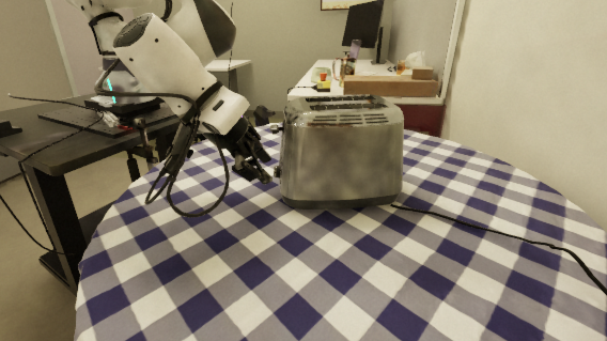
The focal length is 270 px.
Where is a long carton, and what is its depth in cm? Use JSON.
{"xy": [377, 88], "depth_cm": 134.4}
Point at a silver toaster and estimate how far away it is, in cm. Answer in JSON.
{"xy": [338, 130], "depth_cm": 45.5}
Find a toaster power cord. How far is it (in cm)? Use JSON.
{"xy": [594, 280], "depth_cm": 31.3}
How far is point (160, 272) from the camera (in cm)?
38.9
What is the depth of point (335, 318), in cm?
32.0
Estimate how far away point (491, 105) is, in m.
0.935
